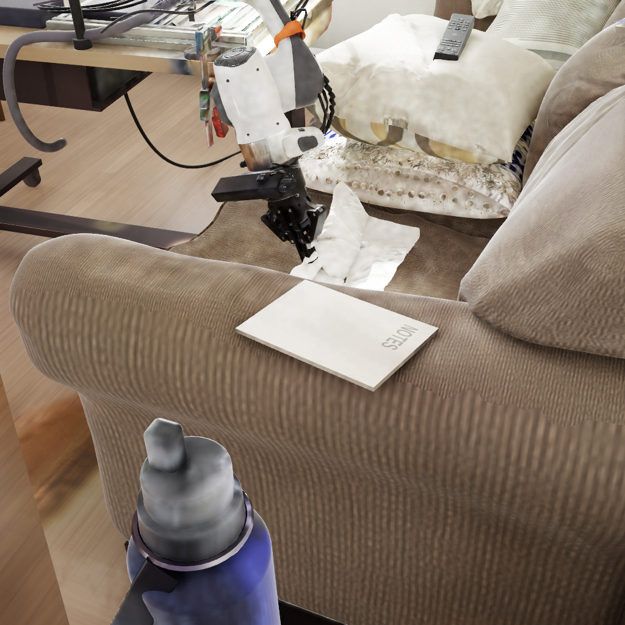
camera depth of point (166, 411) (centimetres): 104
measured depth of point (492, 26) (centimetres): 210
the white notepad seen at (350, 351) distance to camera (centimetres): 86
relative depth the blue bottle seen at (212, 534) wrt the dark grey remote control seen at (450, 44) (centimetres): -106
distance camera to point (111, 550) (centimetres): 156
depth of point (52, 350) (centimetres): 103
